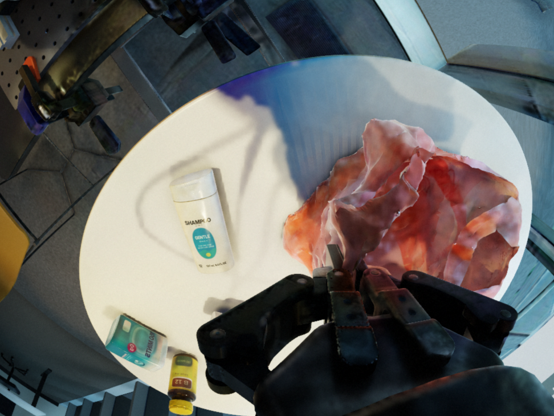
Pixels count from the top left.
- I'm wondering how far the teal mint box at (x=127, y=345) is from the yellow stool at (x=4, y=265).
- About 983 millimetres
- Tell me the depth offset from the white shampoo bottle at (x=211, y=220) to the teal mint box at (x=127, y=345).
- About 60 millimetres
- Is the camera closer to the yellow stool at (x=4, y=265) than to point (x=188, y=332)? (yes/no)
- No
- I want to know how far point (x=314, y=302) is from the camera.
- About 115 millimetres
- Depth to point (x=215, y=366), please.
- About 78 millimetres
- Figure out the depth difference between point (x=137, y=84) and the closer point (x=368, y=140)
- About 846 millimetres
